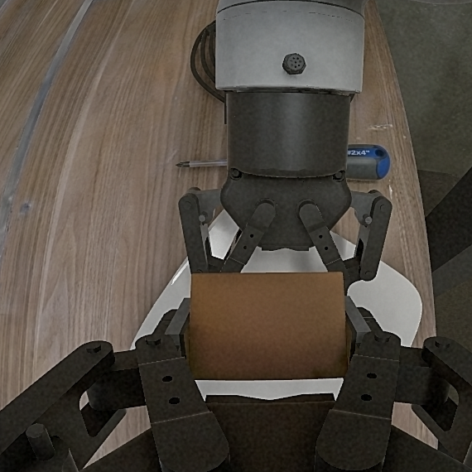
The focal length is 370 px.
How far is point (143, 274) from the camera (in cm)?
33.9
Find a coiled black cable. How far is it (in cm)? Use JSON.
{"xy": [211, 30], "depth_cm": 40.9}
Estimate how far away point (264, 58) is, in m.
0.16
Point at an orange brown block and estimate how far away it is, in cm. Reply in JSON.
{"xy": [311, 340], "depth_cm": 12.5}
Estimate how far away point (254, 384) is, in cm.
31.0
